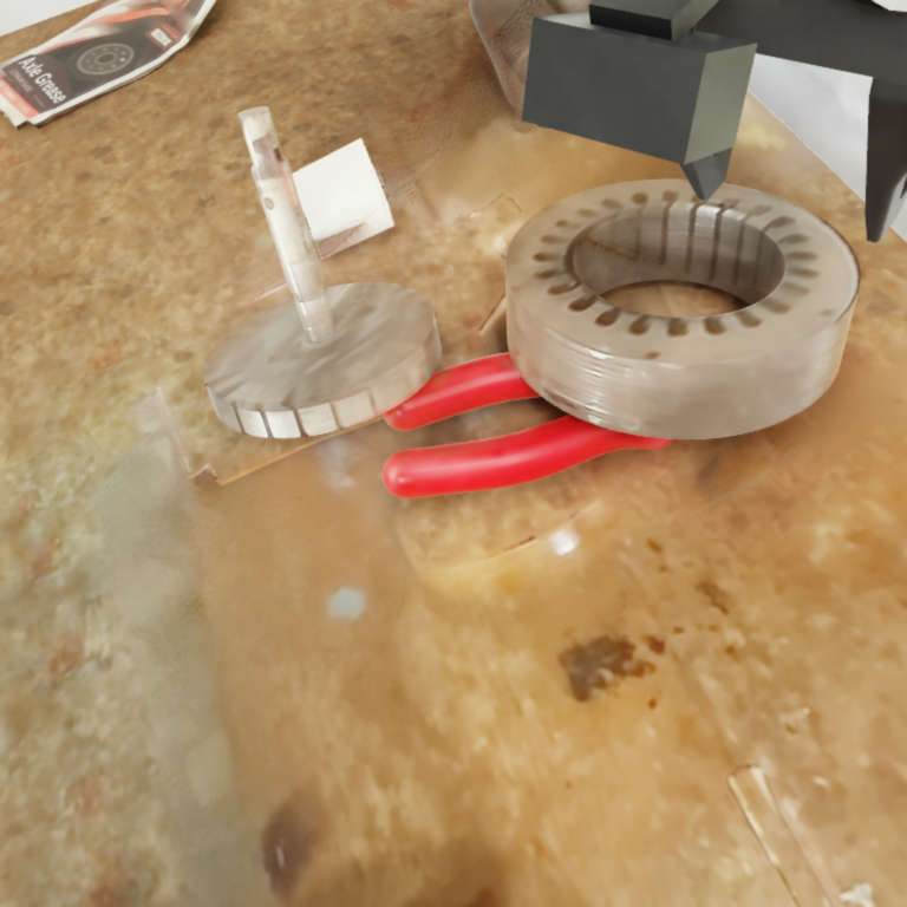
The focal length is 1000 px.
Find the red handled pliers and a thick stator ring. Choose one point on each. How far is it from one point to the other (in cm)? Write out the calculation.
Red handled pliers: pixel (455, 469), depth ≈ 38.4 cm
Thick stator ring: pixel (558, 275), depth ≈ 39.0 cm
Difference in the image plane ≈ 8.6 cm
Depth difference = 39.0 - 38.4 = 0.6 cm
Total distance = sqrt(difference in the image plane^2 + depth difference^2) = sqrt(8.6^2 + 0.6^2) = 8.6 cm
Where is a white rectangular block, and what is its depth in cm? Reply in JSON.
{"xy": [348, 193], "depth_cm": 51.9}
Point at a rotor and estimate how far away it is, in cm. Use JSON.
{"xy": [350, 351], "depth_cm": 41.3}
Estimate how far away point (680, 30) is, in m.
0.207
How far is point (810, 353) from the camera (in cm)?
35.5
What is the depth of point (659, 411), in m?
0.360
